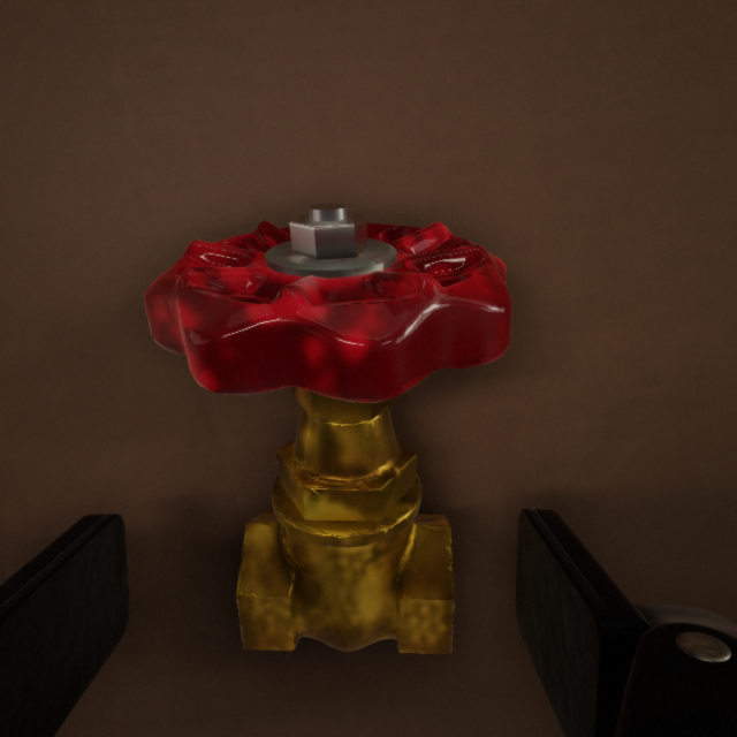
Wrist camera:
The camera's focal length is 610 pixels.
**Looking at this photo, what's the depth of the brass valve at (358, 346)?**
65 millimeters

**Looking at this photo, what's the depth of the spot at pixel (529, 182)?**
116 millimeters

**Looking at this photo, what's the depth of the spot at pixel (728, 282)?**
118 millimeters

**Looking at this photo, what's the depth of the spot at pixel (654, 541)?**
127 millimeters

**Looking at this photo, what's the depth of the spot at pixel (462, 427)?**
124 millimeters

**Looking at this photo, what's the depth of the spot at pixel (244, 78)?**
114 millimeters

